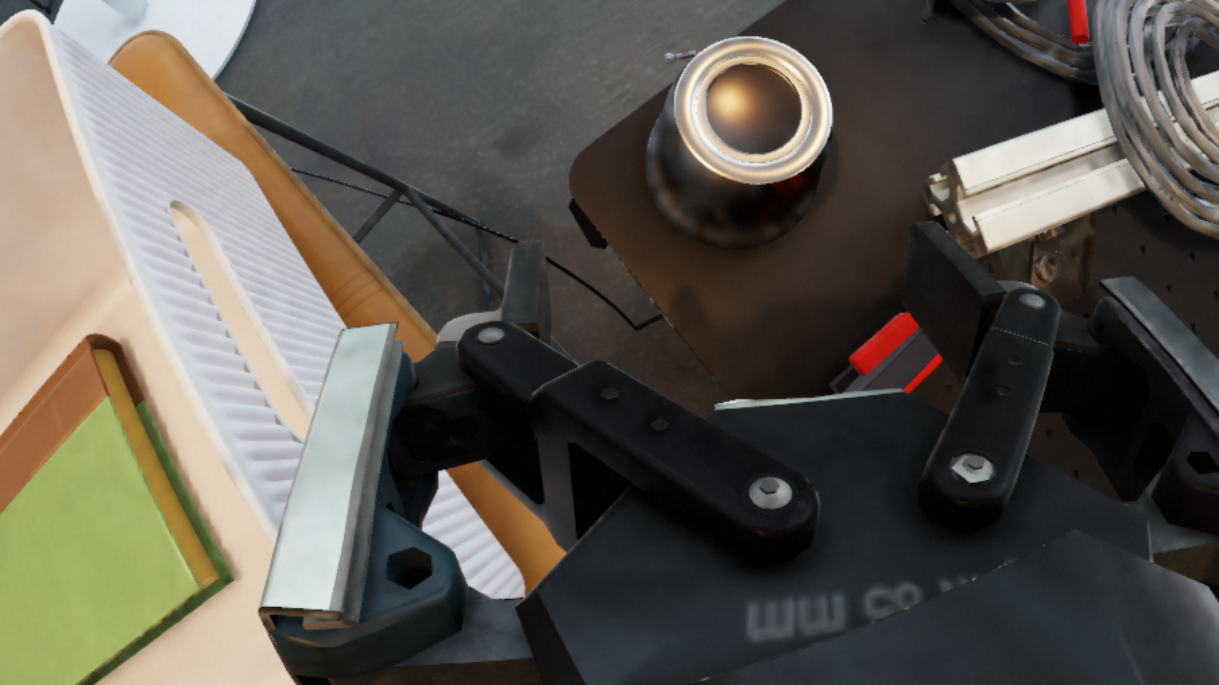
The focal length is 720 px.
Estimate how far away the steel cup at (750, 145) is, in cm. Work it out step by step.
True size ≈ 6.1 cm
Edge pixels: (659, 115), (821, 169)
Size in pixels = √((821 − 659)² + (169 − 115)²) = 171 px
Distance = focal length × true size ÷ size in pixels = 720 × 6.1 ÷ 171 = 25.7 cm
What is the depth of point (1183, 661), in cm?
3.3
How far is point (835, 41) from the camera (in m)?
0.313
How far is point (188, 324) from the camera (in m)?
0.174
